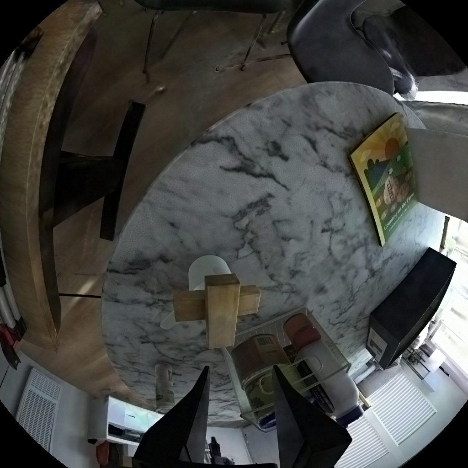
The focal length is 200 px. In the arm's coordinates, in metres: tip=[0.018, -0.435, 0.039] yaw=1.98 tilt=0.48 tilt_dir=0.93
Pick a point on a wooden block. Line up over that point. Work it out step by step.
Wooden block: pixel (217, 303)
Where the gripper would land: (227, 331)
Offset right in the image ~ -0.007 m
Offset up in the image ~ 0.037 m
Image right, in the arm's axes = (cos(yaw), sin(yaw)) = (cos(1.98), sin(1.98)) = (-0.398, 0.917)
Image up, in the arm's axes = (-sin(yaw), cos(yaw)) = (-0.917, -0.398)
Move = offset right * image right + offset up * image up = -0.007 * (-0.398, 0.917) + 0.037 * (-0.917, -0.398) = (-0.031, -0.021) m
New position = tip + move = (0.018, -0.435) + (-0.031, -0.021) = (-0.013, -0.456) m
Length of the move = sqrt((-0.031)**2 + (-0.021)**2) = 0.037 m
Lined up to begin with (within 0.02 m)? 0.037 >= 0.02, so no
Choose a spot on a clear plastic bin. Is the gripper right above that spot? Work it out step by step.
Clear plastic bin: pixel (289, 333)
Where the gripper would land: (227, 331)
Offset right in the image ~ 0.095 m
Offset up in the image ~ -0.085 m
Image right, in the arm's axes = (cos(yaw), sin(yaw)) = (cos(1.98), sin(1.98)) = (-0.398, 0.917)
Image up, in the arm's axes = (-sin(yaw), cos(yaw)) = (-0.917, -0.398)
Move = offset right * image right + offset up * image up = 0.095 * (-0.398, 0.917) + (-0.085) * (-0.917, -0.398) = (0.040, 0.121) m
New position = tip + move = (0.018, -0.435) + (0.040, 0.121) = (0.058, -0.314) m
Length of the move = sqrt(0.040**2 + 0.121**2) = 0.127 m
Lined up (within 0.02 m)? 0.127 >= 0.02, so no
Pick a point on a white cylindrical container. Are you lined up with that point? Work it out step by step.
White cylindrical container: pixel (161, 375)
Where the gripper would land: (227, 331)
Offset right in the image ~ -0.098 m
Offset up in the image ~ -0.155 m
Image right, in the arm's axes = (cos(yaw), sin(yaw)) = (cos(1.98), sin(1.98)) = (-0.398, 0.917)
Image up, in the arm's axes = (-sin(yaw), cos(yaw)) = (-0.917, -0.398)
Move = offset right * image right + offset up * image up = -0.098 * (-0.398, 0.917) + (-0.155) * (-0.917, -0.398) = (0.181, -0.028) m
New position = tip + move = (0.018, -0.435) + (0.181, -0.028) = (0.199, -0.463) m
Length of the move = sqrt(0.181**2 + (-0.028)**2) = 0.183 m
Lined up (within 0.02 m)? 0.183 >= 0.02, so no
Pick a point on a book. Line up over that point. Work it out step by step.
Book: pixel (388, 189)
Where the gripper would land: (227, 331)
Offset right in the image ~ 0.272 m
Offset up in the image ~ 0.110 m
Image right, in the arm's axes = (cos(yaw), sin(yaw)) = (cos(1.98), sin(1.98)) = (-0.398, 0.917)
Image up, in the arm's axes = (-sin(yaw), cos(yaw)) = (-0.917, -0.398)
Move = offset right * image right + offset up * image up = 0.272 * (-0.398, 0.917) + 0.110 * (-0.917, -0.398) = (-0.209, 0.206) m
New position = tip + move = (0.018, -0.435) + (-0.209, 0.206) = (-0.191, -0.229) m
Length of the move = sqrt((-0.209)**2 + 0.206**2) = 0.293 m
Lined up to begin with (within 0.02 m)? 0.293 >= 0.02, so no
